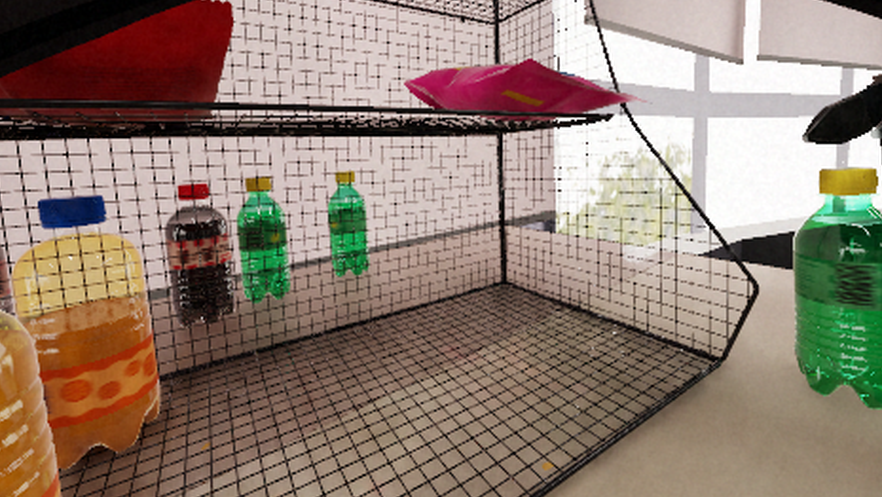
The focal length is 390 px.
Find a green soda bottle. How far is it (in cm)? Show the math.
Location: (867, 308)
Endpoints: (851, 195), (851, 386)
Apparent span = 386 - 195 = 191 px
Real span ≈ 12.8 cm
Distance = focal length · real span / apparent span = 390 · 12.8 / 191 = 26.1 cm
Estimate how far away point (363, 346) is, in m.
0.379
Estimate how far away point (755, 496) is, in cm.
20.3
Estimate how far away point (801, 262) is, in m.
0.283
